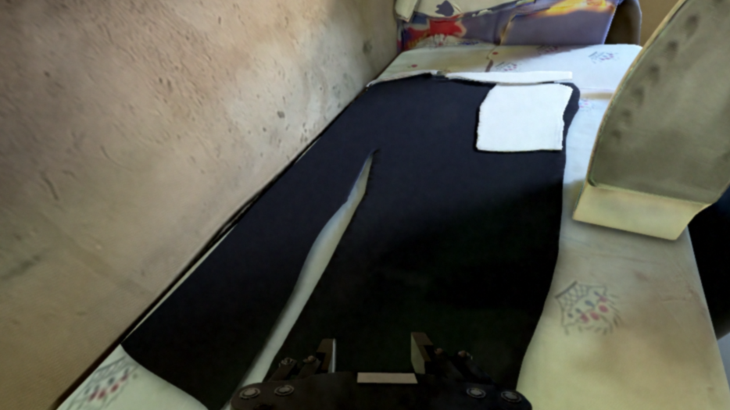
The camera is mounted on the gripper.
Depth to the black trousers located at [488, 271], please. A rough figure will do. 32 cm
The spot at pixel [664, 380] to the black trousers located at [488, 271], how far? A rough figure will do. 15 cm
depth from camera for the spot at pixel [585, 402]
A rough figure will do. 23 cm
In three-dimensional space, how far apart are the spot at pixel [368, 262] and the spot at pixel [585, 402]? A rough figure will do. 22 cm
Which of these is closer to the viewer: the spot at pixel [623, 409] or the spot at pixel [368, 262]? the spot at pixel [623, 409]
